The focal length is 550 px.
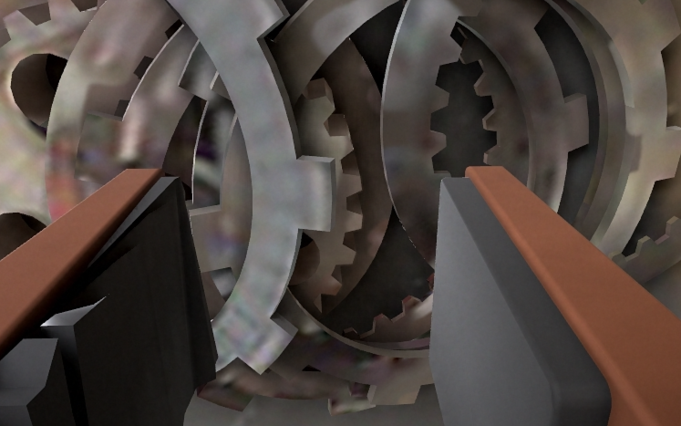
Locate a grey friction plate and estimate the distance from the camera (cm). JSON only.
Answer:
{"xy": [264, 104], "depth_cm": 9.5}

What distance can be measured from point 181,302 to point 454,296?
2.9 centimetres

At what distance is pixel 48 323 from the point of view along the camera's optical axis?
0.035m

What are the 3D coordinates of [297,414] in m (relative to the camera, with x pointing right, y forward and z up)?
(-0.014, 0.178, -0.065)

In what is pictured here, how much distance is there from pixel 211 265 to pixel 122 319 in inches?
2.76

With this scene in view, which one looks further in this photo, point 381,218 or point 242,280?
point 381,218

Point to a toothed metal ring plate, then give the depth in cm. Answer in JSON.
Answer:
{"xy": [403, 77], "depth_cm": 10.7}

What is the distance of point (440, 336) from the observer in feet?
0.205

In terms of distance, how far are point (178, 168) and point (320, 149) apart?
1.17 inches

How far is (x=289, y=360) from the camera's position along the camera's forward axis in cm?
12.9

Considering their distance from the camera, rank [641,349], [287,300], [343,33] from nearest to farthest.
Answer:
[641,349] < [343,33] < [287,300]

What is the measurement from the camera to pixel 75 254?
42 millimetres

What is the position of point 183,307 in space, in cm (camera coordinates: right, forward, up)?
(-1.7, 6.2, -1.1)

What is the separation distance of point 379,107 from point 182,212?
7.6 centimetres

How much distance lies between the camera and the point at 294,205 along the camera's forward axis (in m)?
0.100

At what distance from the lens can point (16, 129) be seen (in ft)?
0.360

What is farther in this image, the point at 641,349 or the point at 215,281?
the point at 215,281

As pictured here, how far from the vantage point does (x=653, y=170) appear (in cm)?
13.8

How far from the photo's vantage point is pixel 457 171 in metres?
0.143
